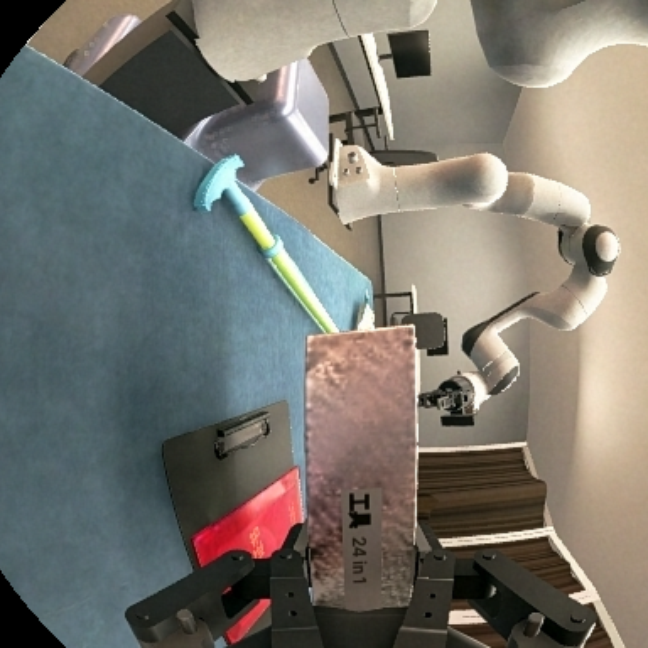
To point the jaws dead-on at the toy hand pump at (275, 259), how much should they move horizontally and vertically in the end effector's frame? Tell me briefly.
The move is 0.103 m left and 0.214 m up.

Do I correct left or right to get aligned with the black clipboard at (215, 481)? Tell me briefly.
My answer: left.

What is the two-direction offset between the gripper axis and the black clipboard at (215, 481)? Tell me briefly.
Move 0.134 m left and 0.021 m down.

